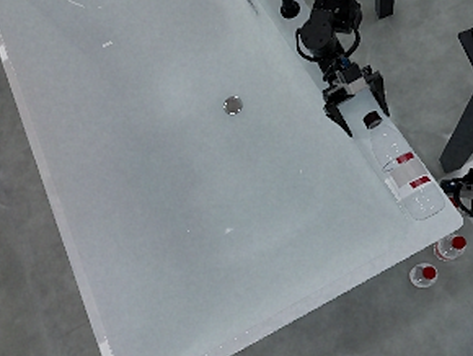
Edge to edge, the empty bottle near x=410, y=177 spans 6.2 cm.
The length of the empty bottle near x=410, y=177 is about 22.2 cm.
The empty bottle near x=410, y=177 has a depth from the camera of 72.5 cm.
